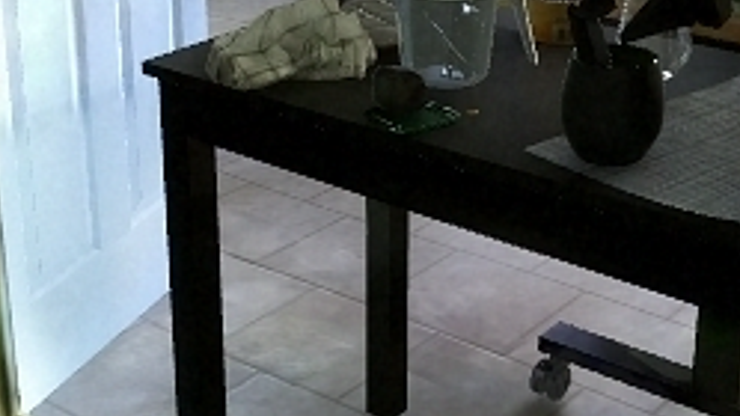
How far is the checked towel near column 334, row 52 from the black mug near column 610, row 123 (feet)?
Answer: About 1.4 ft.
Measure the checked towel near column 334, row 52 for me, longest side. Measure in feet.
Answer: About 0.6 ft.
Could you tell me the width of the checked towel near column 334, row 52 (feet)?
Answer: About 0.3 ft.
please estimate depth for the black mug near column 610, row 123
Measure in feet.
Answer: About 4.3 ft.
